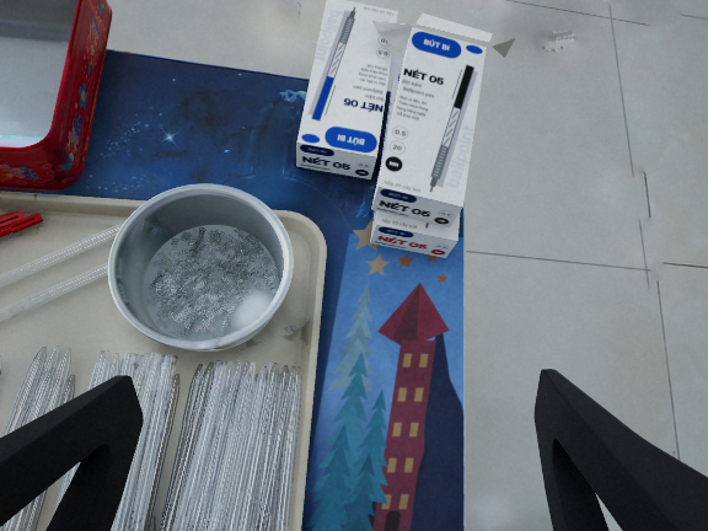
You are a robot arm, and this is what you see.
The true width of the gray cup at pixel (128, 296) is 114 mm.
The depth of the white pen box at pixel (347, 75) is 473 mm.
